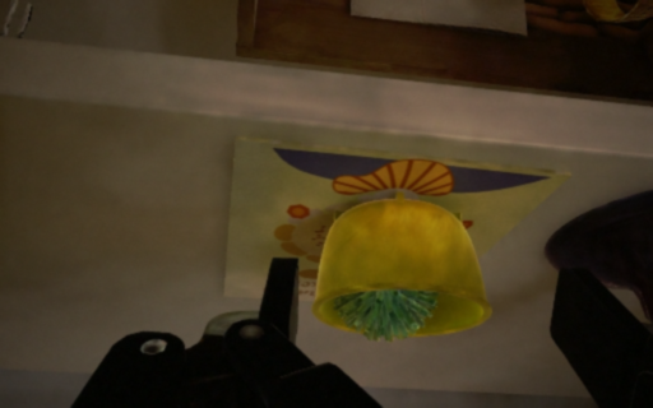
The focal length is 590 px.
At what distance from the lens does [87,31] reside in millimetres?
535

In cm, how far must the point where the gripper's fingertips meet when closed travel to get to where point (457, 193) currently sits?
3.7

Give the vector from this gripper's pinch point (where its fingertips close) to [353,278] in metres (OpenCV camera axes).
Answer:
(-0.020, 0.000, 0.005)

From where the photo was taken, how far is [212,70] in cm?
16.8

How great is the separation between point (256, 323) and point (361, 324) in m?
0.088

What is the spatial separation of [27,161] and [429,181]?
0.128 m

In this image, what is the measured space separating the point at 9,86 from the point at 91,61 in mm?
22

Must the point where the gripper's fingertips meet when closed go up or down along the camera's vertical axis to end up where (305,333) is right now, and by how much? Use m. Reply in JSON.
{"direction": "down", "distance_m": 0.058}

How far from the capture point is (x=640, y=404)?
9.4 cm

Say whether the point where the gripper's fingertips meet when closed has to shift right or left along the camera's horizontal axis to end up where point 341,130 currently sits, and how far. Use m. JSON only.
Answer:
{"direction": "left", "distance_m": 0.024}

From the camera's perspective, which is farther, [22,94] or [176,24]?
[176,24]

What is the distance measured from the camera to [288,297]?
0.454ft

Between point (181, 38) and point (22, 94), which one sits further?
point (181, 38)

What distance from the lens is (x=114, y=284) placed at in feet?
0.957

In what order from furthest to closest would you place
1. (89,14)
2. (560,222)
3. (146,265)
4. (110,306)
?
(89,14) → (110,306) → (146,265) → (560,222)

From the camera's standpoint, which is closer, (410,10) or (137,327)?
(137,327)

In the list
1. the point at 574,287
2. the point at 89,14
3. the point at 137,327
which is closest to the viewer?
the point at 574,287

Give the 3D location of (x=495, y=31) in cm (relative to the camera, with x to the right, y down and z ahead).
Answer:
(11.6, -11.9, 40.5)

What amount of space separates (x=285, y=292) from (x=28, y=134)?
93 mm

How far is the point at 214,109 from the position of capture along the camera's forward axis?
0.162 m

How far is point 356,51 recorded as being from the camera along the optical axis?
38.1 centimetres

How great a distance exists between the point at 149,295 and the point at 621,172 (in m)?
0.227

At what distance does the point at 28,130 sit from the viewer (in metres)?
0.170

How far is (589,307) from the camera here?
14.4 cm

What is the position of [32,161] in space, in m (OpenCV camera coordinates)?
(-0.093, -0.014, 0.186)

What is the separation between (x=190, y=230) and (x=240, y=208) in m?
0.035

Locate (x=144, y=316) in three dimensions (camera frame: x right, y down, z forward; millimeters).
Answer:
(-106, 66, 341)
